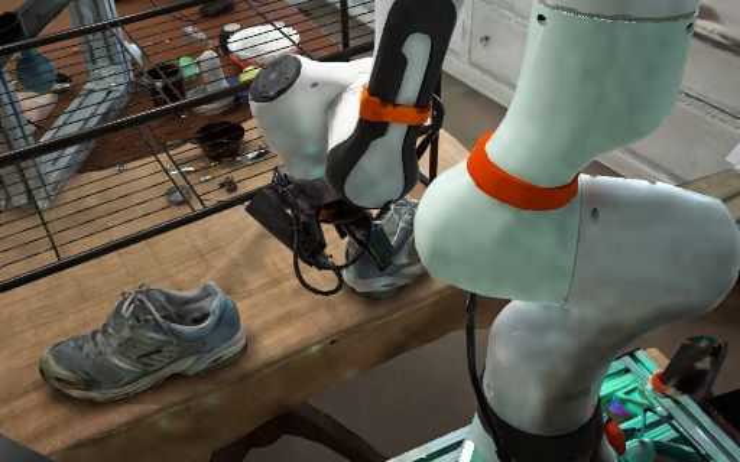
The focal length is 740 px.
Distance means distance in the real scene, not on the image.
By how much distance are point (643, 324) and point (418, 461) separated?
1.224ft

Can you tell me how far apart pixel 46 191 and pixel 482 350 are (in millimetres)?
1202

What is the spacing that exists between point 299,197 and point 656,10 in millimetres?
552

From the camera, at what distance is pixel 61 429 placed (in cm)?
93.7

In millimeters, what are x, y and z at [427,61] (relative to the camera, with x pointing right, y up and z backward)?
(52, 155, -676)

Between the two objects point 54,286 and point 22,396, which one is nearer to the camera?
point 22,396

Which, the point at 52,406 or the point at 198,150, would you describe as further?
the point at 198,150

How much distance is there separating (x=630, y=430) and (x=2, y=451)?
63.7cm

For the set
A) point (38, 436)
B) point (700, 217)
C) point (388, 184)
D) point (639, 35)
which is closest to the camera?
point (639, 35)

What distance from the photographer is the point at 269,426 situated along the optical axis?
4.817 ft

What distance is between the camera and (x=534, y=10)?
0.516m

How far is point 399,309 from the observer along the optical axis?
1.081 meters

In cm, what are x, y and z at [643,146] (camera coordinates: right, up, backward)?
(92.6, 28.6, -251.1)

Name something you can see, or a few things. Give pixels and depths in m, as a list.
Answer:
- black metal shoe rack [139, 16]: 1.129 m
- sneaker [146, 351]: 0.952 m

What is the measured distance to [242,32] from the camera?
5.395ft

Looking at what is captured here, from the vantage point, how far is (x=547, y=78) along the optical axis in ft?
1.670

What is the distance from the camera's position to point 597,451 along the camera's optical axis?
0.722m

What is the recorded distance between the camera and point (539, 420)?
679 millimetres
